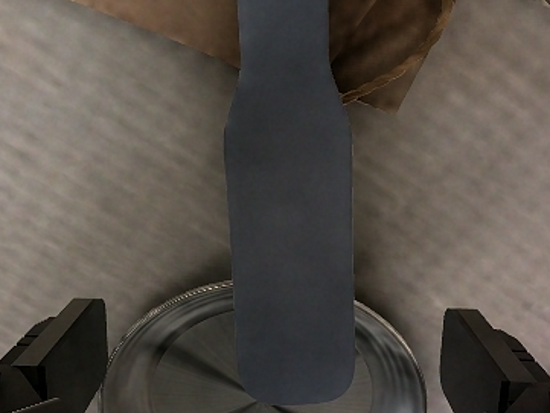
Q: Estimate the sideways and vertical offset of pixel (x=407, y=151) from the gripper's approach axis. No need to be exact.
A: 5 cm right; 4 cm up
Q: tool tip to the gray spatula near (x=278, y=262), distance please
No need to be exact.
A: 3 cm
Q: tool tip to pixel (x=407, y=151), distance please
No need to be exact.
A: 9 cm
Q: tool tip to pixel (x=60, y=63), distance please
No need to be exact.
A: 11 cm
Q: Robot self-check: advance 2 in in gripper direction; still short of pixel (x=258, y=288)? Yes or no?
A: no
